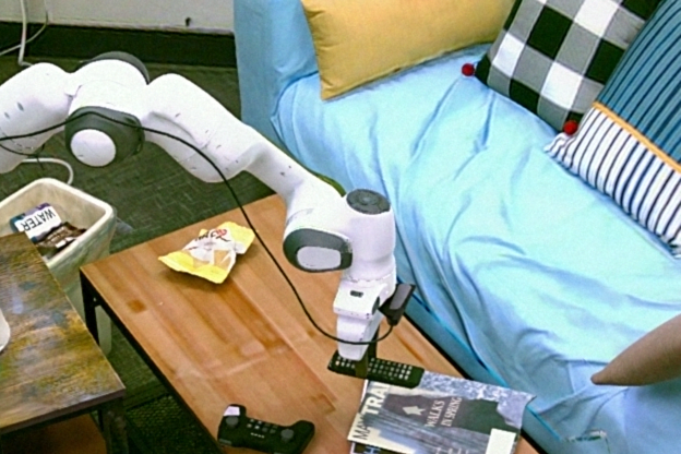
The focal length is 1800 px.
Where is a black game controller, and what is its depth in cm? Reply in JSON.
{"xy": [270, 441], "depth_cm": 302.9}
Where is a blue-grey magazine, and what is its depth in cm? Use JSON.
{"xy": [456, 427], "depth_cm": 307.9}
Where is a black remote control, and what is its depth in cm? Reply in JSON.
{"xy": [386, 375], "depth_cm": 303.6}
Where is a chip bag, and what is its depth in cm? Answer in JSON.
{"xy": [225, 238], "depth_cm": 346.3}
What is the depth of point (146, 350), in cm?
327.2
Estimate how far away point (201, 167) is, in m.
2.773
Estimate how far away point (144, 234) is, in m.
4.294
